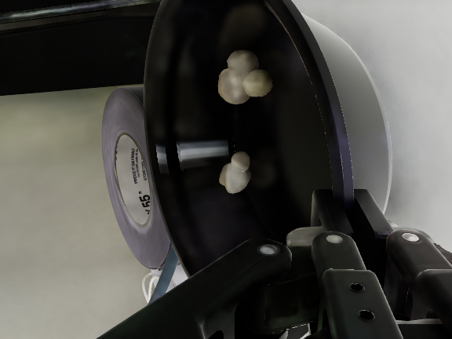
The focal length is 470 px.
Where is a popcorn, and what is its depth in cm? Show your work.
Pixel: (246, 72)
Endpoints: (220, 94), (258, 66)
Apparent span = √((258 − 220)² + (94 − 66)²) = 47 px
Real span ≈ 2.7 cm
Distance from the camera = focal length × real span / apparent span = 470 × 2.7 / 47 = 27.0 cm
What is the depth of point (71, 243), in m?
0.85
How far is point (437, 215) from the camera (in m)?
0.21
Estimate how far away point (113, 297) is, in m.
0.75
